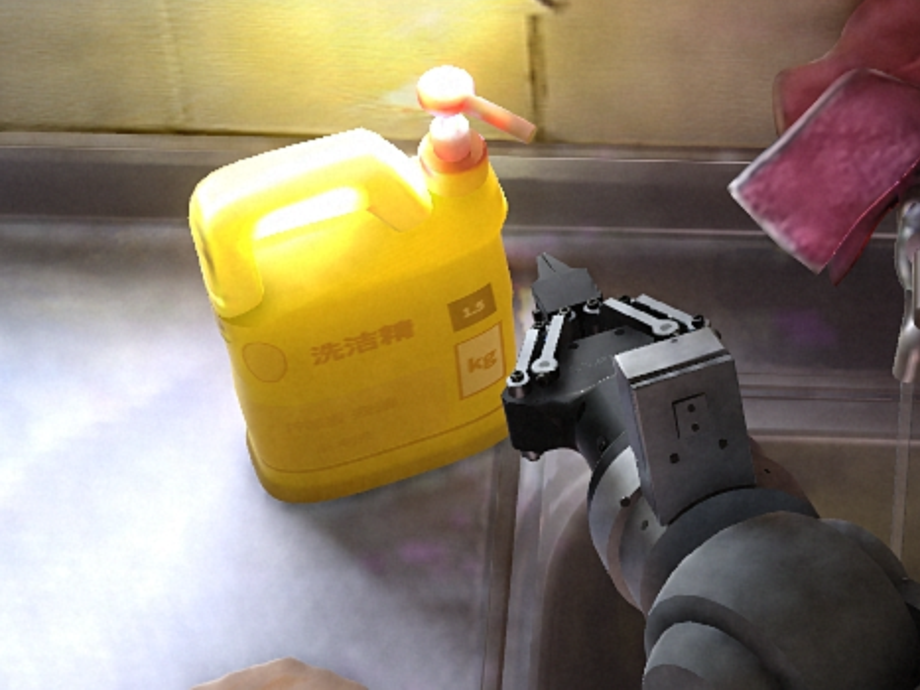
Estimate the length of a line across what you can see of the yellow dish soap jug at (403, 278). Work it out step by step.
Actual span ≈ 14.3 cm
Endpoints: (216, 327), (504, 252)
Apparent span = √((504 − 216)² + (327 − 252)²) = 298 px
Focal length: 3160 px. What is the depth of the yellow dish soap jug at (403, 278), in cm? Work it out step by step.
Distance from the camera = focal length × actual span / apparent span = 3160 × 14.3 / 298 = 151.6 cm
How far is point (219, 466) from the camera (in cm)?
163.9
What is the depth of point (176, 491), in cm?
163.0
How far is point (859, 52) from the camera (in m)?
1.539
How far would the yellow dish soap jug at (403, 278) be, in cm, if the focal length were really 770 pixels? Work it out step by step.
Distance from the camera = focal length × actual span / apparent span = 770 × 14.3 / 298 = 36.9 cm
